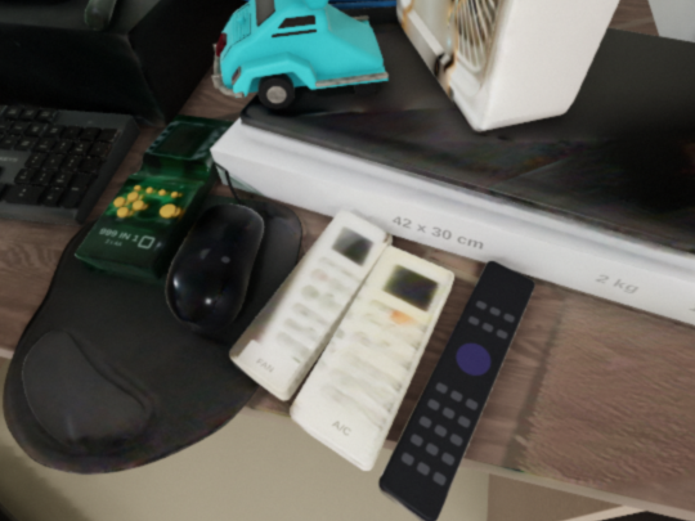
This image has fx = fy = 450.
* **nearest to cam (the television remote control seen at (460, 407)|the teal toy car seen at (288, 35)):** the television remote control
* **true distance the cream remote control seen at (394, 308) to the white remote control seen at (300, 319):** 66 millimetres
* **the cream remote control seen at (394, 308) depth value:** 317 millimetres
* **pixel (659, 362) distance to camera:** 311 millimetres
